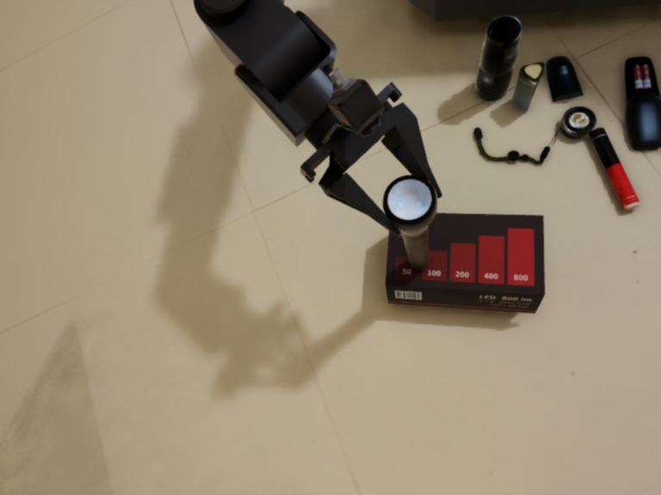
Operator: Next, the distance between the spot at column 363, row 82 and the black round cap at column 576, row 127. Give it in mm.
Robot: 551 mm
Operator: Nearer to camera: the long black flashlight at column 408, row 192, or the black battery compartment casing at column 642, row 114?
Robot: the long black flashlight
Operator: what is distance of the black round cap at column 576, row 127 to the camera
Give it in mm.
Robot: 692 mm
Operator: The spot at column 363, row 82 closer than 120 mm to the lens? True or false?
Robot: false
